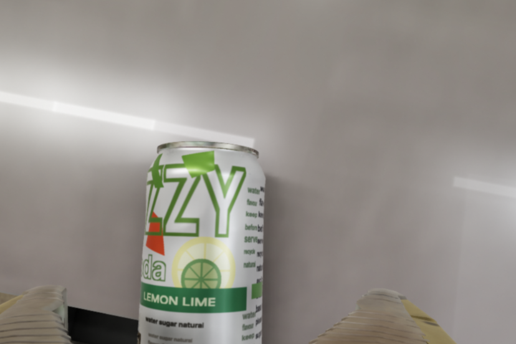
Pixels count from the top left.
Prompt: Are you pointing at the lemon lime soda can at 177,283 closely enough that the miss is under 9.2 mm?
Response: No.

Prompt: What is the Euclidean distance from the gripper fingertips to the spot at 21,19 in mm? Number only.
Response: 232

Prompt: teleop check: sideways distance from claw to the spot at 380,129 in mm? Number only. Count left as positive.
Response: -97

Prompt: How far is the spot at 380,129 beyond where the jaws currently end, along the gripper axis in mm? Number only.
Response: 102

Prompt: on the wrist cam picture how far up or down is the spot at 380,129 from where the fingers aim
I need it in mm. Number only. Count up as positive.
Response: 74

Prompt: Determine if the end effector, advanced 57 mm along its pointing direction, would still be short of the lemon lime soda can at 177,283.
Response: No.

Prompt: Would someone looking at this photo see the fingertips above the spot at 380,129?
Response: No.

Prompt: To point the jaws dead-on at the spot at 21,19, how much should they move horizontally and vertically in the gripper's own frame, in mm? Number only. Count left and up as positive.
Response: [134, 146]

